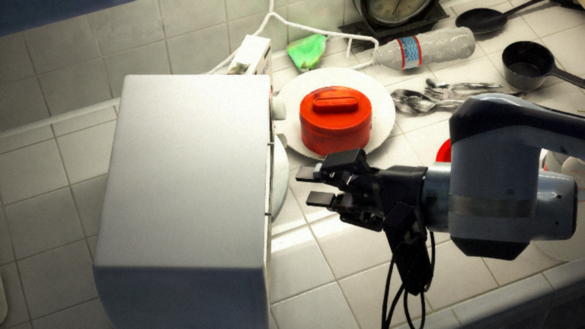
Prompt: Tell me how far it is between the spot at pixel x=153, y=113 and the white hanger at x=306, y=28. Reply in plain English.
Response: About 1.2 feet.

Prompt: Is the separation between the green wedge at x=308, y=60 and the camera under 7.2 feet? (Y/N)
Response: Y

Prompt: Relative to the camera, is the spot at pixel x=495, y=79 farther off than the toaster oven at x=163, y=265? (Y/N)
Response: Y

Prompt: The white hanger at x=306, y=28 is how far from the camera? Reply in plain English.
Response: Its depth is about 5.2 feet.

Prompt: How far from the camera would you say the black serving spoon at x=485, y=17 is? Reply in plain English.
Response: Depth: 5.6 feet.

